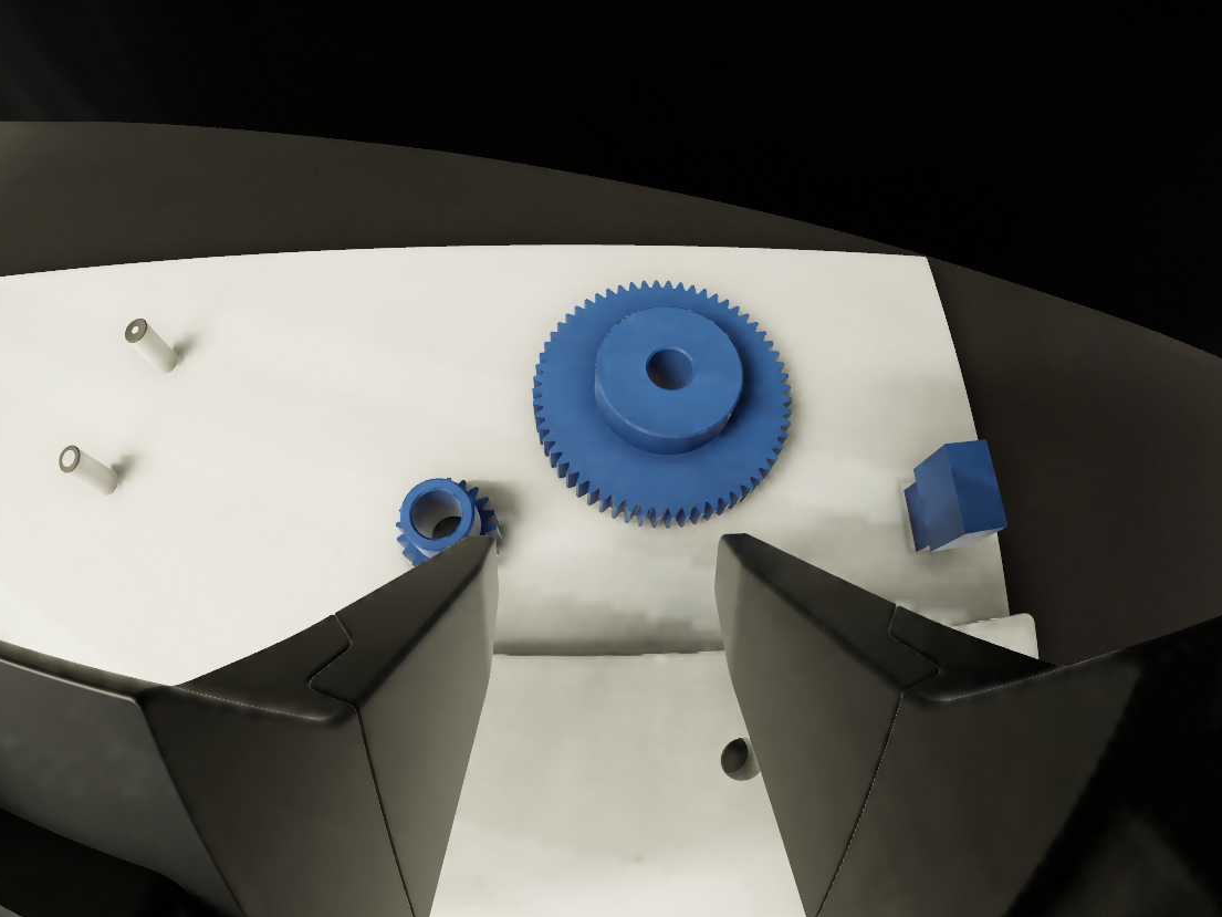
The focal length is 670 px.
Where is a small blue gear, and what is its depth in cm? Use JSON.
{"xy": [474, 519], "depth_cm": 13.3}
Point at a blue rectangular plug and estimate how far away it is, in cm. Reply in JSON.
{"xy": [951, 497], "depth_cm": 12.9}
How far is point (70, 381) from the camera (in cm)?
16.8
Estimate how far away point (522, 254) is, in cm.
18.8
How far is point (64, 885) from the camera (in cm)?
2.2
